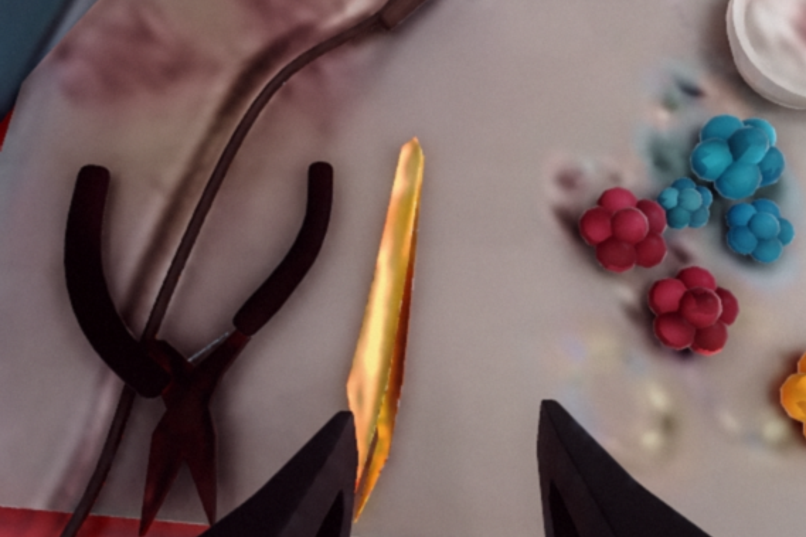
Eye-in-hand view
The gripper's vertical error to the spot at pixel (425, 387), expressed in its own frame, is 0.03 meters down.
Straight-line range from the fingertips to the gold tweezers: 0.06 meters.
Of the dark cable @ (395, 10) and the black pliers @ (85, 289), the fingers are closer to the black pliers.
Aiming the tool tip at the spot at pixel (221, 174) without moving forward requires 0.08 meters to the left and 0.02 meters up.
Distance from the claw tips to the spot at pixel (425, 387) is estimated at 0.06 meters.
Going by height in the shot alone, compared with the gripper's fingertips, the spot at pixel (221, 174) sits higher.
